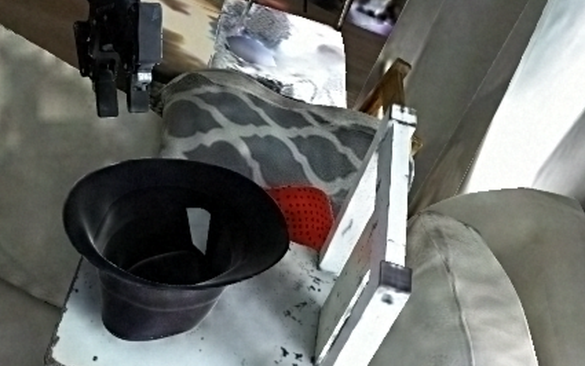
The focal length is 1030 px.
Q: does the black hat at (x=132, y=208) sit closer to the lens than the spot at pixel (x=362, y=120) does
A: Yes.
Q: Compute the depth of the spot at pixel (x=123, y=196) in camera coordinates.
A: Looks like 1081 millimeters.
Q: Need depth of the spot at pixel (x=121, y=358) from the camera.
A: It's 1035 millimeters away.
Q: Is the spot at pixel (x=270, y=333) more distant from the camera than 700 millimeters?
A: Yes.
